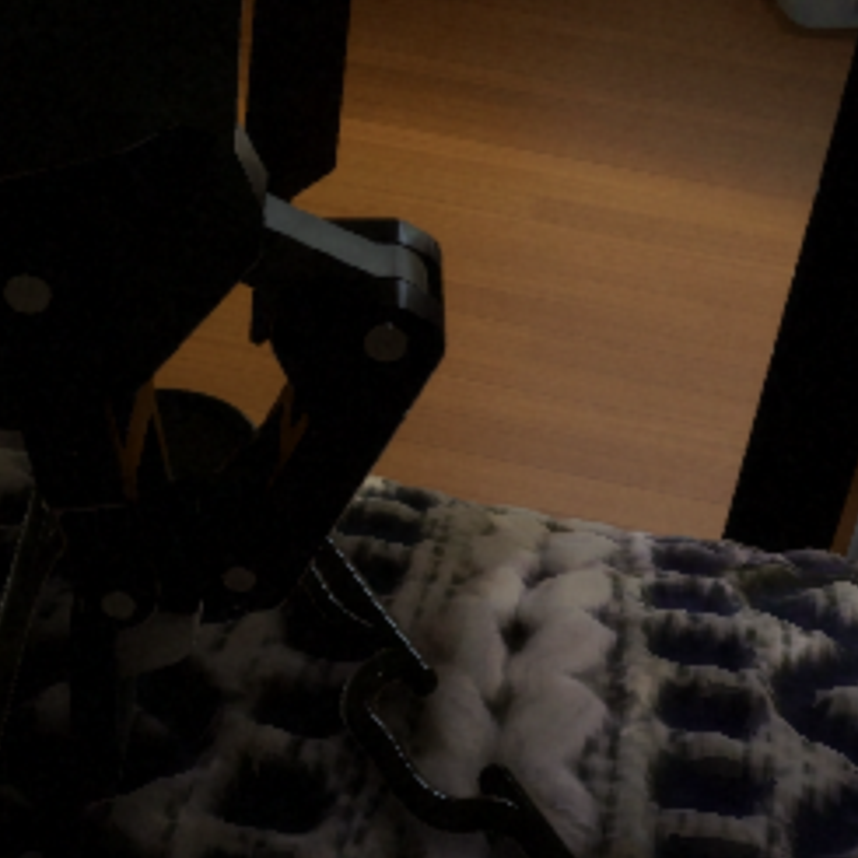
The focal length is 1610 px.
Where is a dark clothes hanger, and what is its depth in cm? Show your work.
Location: (400, 779)
Opposite edges: (441, 831), (514, 776)
Span in the image = sqrt((514 - 441)^2 + (831 - 776)^2) = 91 px
Physical span: about 1.6 cm
Distance = focal length * physical span / span in the image = 1610 * 1.6 / 91 = 28.3 cm
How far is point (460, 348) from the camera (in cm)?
154.4
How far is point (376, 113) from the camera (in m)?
1.97
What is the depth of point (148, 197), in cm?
20.7
